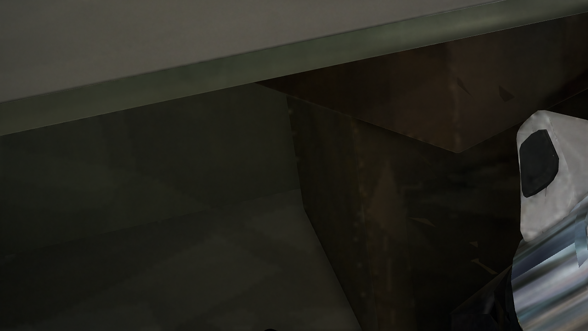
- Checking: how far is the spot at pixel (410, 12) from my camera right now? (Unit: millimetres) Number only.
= 379
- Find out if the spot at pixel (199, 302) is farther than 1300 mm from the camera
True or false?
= false
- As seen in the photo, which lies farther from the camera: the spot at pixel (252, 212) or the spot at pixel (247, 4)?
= spot at pixel (252, 212)
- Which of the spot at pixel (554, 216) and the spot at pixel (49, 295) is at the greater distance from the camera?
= spot at pixel (49, 295)
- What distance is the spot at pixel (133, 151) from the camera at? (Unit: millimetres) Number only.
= 866
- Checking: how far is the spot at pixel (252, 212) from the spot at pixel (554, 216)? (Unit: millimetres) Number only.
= 500
